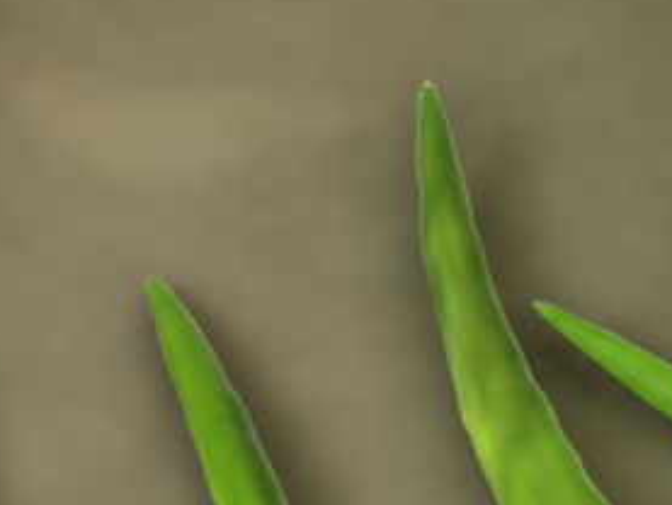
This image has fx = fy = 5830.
The camera's distance to the point at (544,503) comes out to one hundred fifteen centimetres.
The point at (551,457) is at a depth of one hundred sixteen centimetres.
The point at (503,481) appears at a camera distance of one hundred seventeen centimetres.
